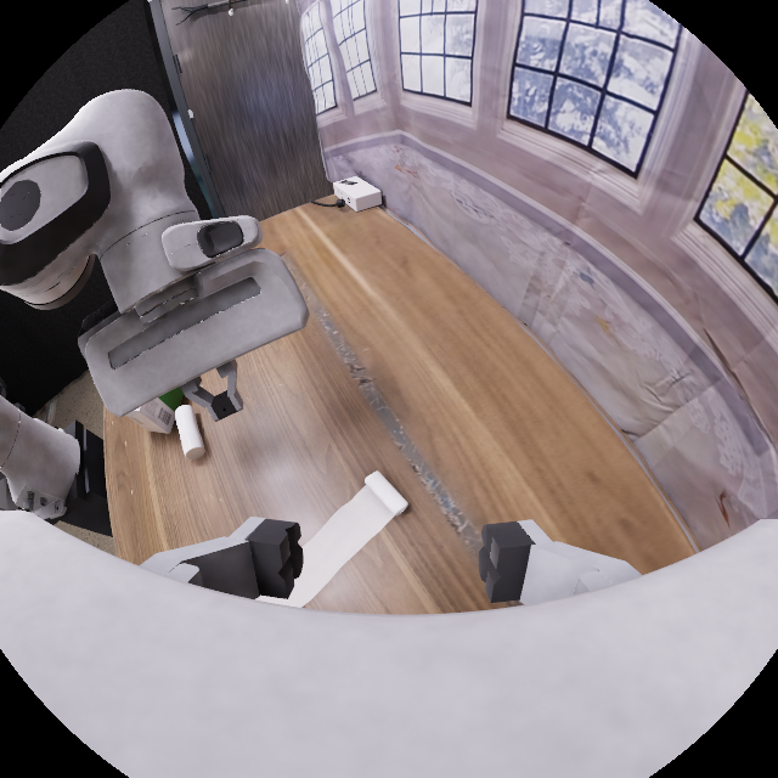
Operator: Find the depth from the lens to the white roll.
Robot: 0.392 metres.
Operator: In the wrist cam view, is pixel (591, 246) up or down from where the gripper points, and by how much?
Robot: 0.196 metres up.
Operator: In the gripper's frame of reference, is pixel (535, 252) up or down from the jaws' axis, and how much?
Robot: 0.215 metres up.
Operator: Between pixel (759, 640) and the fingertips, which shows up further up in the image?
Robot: The fingertips.
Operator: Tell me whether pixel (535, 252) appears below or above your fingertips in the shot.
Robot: Above.
